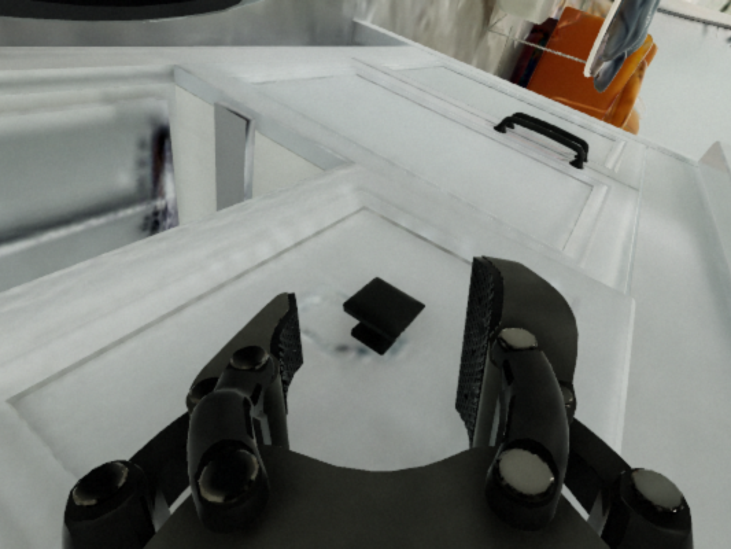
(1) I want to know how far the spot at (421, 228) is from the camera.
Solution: 24.8 centimeters
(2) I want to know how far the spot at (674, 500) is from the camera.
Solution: 6.2 centimeters
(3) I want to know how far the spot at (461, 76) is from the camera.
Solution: 72.9 centimeters
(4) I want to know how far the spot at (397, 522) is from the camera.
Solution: 5.4 centimeters
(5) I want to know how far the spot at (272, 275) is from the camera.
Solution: 19.3 centimeters
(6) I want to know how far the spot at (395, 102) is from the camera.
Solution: 49.3 centimeters
